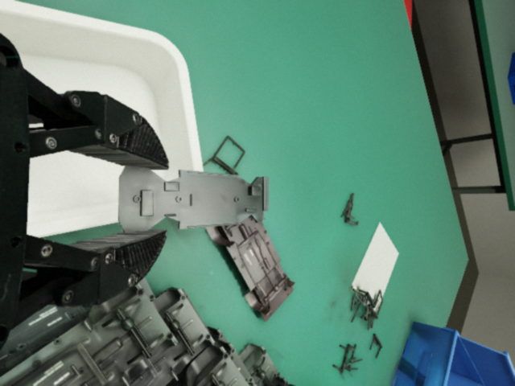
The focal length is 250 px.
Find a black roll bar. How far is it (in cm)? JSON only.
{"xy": [218, 162], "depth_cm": 35.0}
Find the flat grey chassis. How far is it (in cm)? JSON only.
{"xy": [140, 210], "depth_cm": 17.4}
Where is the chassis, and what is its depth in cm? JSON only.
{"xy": [249, 252], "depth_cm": 35.9}
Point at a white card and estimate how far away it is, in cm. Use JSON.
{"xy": [372, 278], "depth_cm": 59.3}
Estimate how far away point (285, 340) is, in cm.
42.7
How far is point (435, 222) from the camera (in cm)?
84.0
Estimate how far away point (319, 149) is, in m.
0.489
